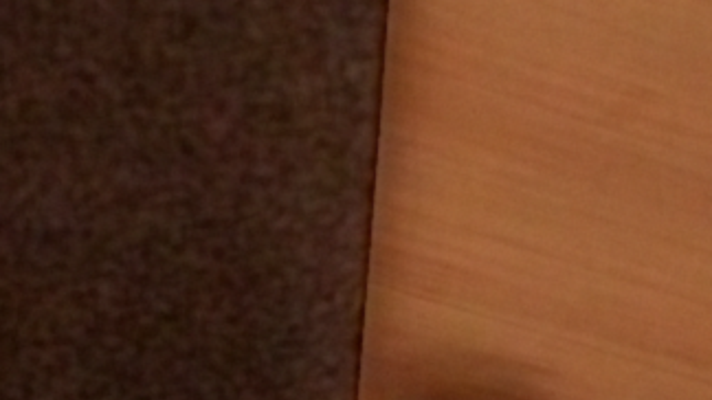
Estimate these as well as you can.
Query: I'm trying to tell which is farther from the camera, the spot at pixel (581, 390) or the black eraser at (91, 161).
Result: the spot at pixel (581, 390)
Query: What's the z-distance of the spot at pixel (238, 91) from the camera?
Result: ~10 cm
Query: Tell me how far into the scene the spot at pixel (141, 396) sits, measured from the camera.
Result: ~11 cm
Query: Estimate the distance between the camera and the spot at pixel (174, 321).
Result: ~11 cm
Query: depth of the spot at pixel (480, 324)
Result: ~15 cm
